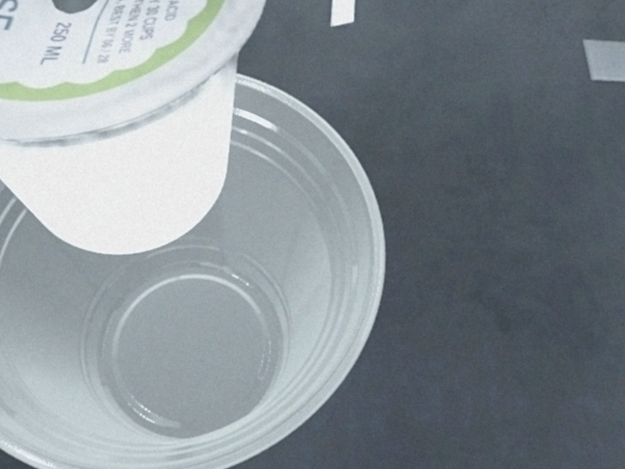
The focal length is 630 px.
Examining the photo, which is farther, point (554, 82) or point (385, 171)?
point (554, 82)

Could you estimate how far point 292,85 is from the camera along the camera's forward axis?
24.4cm

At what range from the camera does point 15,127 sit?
60 millimetres

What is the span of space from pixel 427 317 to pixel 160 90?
0.153 m

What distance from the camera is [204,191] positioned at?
0.097m

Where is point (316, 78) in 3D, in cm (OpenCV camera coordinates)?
(0.1, -6.2, 24.7)

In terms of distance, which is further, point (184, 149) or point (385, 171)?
point (385, 171)

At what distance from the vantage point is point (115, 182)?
78 mm

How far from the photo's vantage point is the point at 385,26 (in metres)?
0.263

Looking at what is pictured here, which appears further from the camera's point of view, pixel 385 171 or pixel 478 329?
pixel 385 171

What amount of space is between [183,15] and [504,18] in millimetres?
229

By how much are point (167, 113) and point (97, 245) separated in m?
0.037

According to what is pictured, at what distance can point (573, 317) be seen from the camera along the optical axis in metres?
0.205

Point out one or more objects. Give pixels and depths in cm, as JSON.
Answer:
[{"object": "white coffee capsule", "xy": [97, 78], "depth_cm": 6.6}]

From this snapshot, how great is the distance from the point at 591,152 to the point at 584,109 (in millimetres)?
20

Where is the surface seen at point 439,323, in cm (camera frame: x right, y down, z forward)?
(3.9, 2.8, 20.1)

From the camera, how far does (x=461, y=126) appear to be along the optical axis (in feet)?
0.785

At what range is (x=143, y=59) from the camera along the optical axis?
67 millimetres
